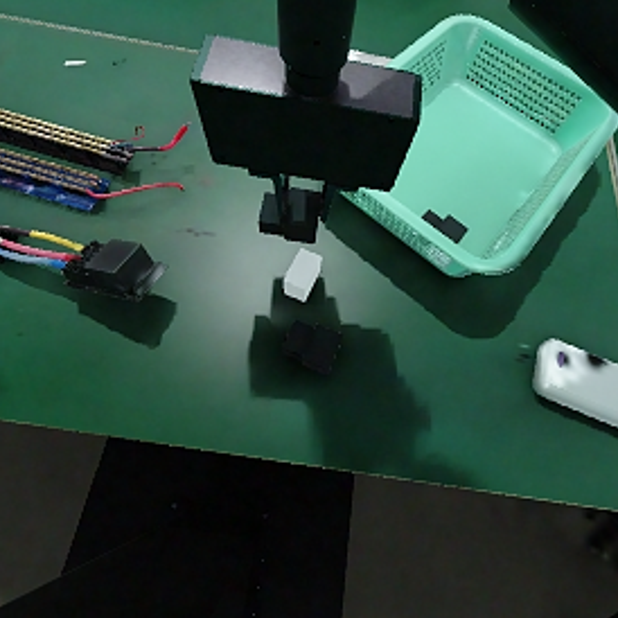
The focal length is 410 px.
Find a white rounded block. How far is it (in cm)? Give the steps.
Location: (607, 393)
Endpoints: (589, 417), (611, 363)
Apparent span = sqrt((611 - 589)^2 + (417 - 363)^2) = 58 px
Actual span: about 7.2 cm
Distance = focal length * actual span / apparent span = 410 * 7.2 / 58 = 50.9 cm
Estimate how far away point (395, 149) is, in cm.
29.8
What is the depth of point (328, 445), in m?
0.458
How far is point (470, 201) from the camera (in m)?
0.626
